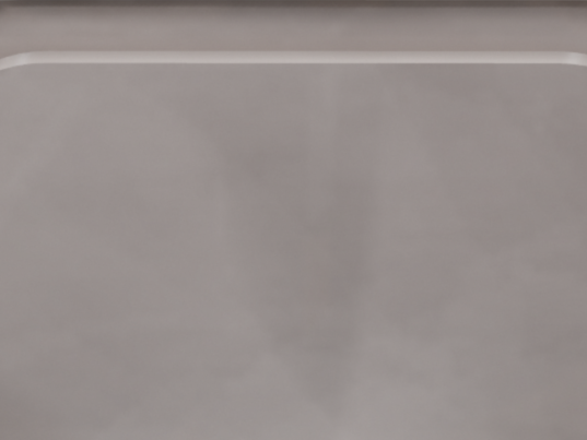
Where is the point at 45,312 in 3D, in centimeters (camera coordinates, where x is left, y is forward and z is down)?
(2.7, 11.3, 1.0)

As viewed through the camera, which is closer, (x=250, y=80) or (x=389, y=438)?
(x=250, y=80)

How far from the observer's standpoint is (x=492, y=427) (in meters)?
0.12

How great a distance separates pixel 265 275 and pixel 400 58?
0.092 ft

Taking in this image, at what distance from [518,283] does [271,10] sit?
39 millimetres

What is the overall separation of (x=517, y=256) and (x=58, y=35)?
0.165 feet

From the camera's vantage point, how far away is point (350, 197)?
103 mm

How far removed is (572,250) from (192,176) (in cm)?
3.9

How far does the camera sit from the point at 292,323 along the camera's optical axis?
0.11 m

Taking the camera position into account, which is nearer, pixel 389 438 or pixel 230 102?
pixel 230 102

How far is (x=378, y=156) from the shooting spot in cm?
10.0

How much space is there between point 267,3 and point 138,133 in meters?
0.02

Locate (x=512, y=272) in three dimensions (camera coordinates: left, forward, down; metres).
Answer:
(-0.023, 0.107, 0.005)

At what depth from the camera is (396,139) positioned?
0.10 metres

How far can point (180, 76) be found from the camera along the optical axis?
0.318ft

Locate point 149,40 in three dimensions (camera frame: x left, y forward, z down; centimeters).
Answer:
(1.3, 9.7, -1.7)

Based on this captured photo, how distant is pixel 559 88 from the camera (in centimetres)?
9.5

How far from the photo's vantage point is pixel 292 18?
0.10m

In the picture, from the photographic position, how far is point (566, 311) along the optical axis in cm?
10.9
